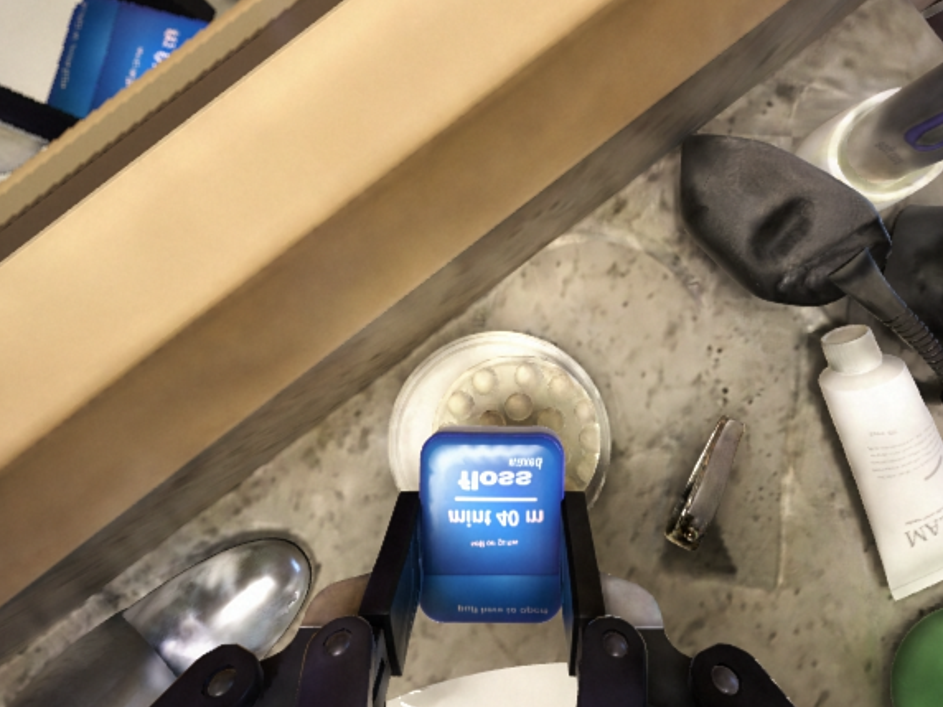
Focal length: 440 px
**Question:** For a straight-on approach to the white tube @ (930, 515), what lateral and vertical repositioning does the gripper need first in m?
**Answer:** 0.166 meters to the right, 0.032 meters down

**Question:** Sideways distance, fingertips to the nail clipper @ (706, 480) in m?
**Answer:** 0.083 meters to the right

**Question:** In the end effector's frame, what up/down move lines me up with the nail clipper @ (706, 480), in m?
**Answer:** 0.025 meters down

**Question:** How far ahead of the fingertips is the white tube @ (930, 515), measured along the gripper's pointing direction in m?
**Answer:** 0.031 meters

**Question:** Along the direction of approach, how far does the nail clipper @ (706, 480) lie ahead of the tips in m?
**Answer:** 0.043 meters

